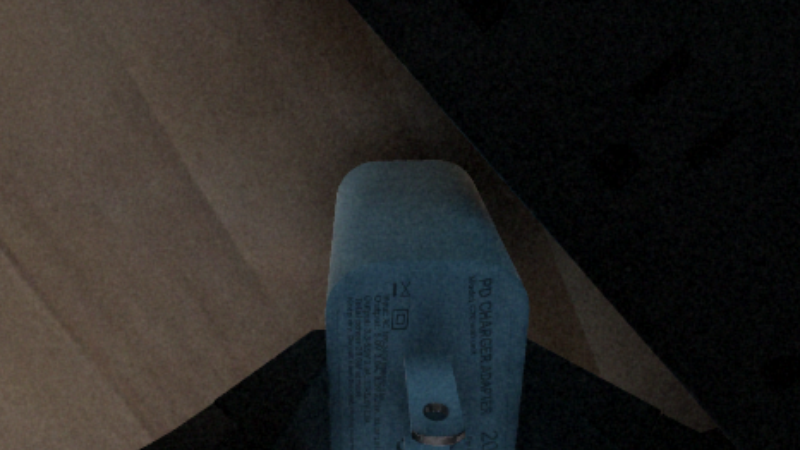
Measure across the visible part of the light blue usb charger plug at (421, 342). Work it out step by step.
True span ≈ 2.8 cm
Opposite edges: (326, 342), (527, 342)
Span in pixels = 527 - 326 = 201 px
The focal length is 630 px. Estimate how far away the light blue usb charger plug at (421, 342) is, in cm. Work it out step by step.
Depth = focal length · true span / span in pixels = 630 · 2.8 / 201 = 8.8 cm
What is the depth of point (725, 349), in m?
0.100
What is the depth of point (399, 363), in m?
0.088
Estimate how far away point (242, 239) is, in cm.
14.0
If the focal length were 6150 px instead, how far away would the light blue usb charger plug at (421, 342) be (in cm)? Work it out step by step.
Depth = focal length · true span / span in pixels = 6150 · 2.8 / 201 = 85.7 cm
